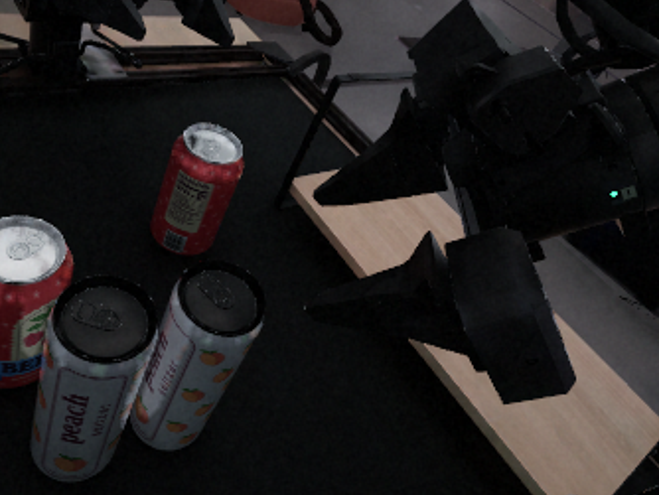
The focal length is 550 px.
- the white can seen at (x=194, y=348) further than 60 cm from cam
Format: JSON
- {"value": false}
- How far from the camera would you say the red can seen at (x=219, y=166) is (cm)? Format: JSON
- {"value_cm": 46.0}
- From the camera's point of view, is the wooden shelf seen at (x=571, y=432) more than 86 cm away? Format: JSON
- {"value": false}
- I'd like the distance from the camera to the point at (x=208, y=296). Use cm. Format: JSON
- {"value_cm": 32.1}
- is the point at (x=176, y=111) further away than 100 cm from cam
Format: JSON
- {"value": false}
